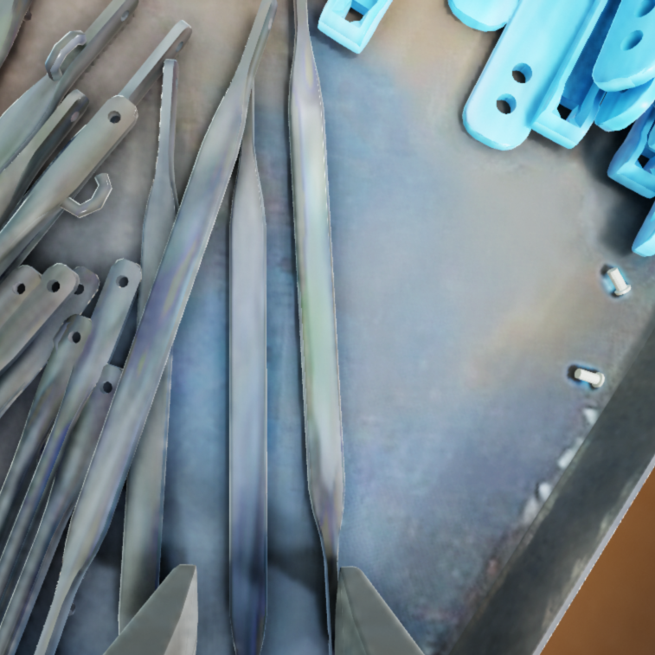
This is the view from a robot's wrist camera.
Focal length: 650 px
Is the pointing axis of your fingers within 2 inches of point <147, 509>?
Yes

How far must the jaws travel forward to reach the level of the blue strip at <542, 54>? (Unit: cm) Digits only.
4.2

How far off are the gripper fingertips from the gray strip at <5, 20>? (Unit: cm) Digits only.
10.2

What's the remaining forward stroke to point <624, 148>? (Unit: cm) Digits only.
3.5

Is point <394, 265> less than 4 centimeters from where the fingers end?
No

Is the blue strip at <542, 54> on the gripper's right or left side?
right

